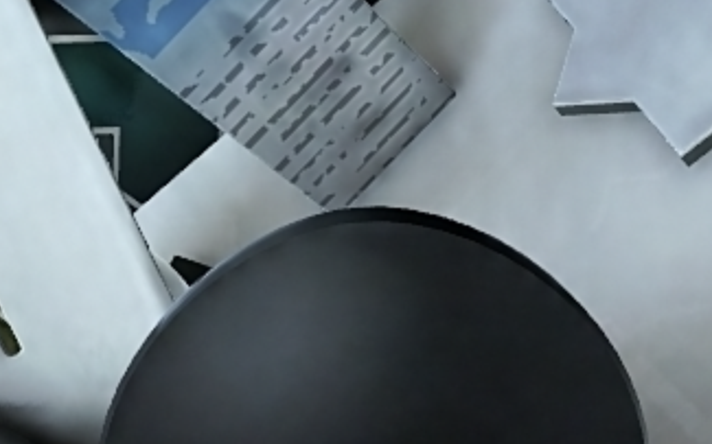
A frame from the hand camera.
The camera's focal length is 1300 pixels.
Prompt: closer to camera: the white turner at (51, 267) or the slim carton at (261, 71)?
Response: Looking at the white turner at (51, 267) and the slim carton at (261, 71), the camera sits closer to the white turner.

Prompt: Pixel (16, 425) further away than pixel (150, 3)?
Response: no

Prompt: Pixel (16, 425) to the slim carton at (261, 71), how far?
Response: The segment joining pixel (16, 425) and the slim carton at (261, 71) has a length of 0.215 m.

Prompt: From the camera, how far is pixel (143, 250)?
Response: The camera sees pixel (143, 250) at a depth of 0.253 m.

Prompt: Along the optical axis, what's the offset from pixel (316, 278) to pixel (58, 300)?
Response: The camera's distance to pixel (58, 300) is greater than its distance to pixel (316, 278) by 0.126 m.

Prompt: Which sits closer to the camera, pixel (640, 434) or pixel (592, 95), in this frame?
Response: Of pixel (592, 95) and pixel (640, 434), the one nearer the lens is pixel (640, 434).

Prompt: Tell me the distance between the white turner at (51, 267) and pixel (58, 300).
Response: The distance of the white turner at (51, 267) from pixel (58, 300) is about 0.007 m.

